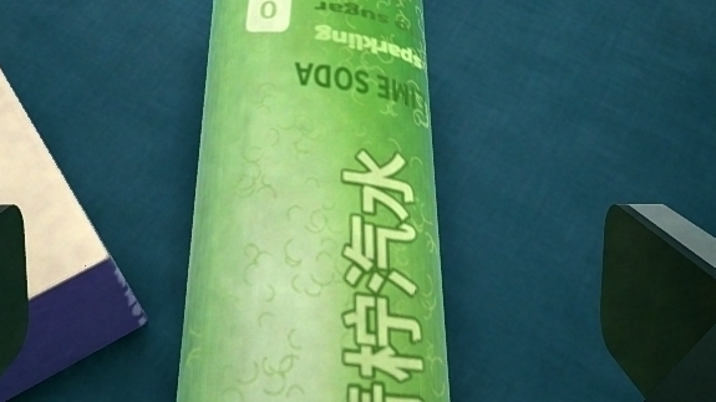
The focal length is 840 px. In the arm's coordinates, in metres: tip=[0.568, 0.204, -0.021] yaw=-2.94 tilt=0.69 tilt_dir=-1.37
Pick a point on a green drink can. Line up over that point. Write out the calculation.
Green drink can: pixel (278, 205)
Where the gripper would land: (314, 314)
Offset right in the picture ≈ -0.007 m
Offset up in the picture ≈ 0.022 m
Picture right, in the arm's axes = (cos(yaw), sin(yaw)) = (cos(-2.94), sin(-2.94)) = (-0.980, -0.200)
Picture up, in the arm's axes = (-sin(yaw), cos(yaw)) = (0.200, -0.980)
Move = offset right × picture right + offset up × picture up = -0.007 × (-0.980, -0.200) + 0.022 × (0.200, -0.980) = (0.011, -0.020) m
New position = tip + move = (0.568, 0.204) + (0.011, -0.020) = (0.579, 0.184) m
Distance to move = √(0.011² + (-0.020)²) = 0.023 m
Lined up already (within 0.02 m)? 0.023 ≥ 0.02, so no
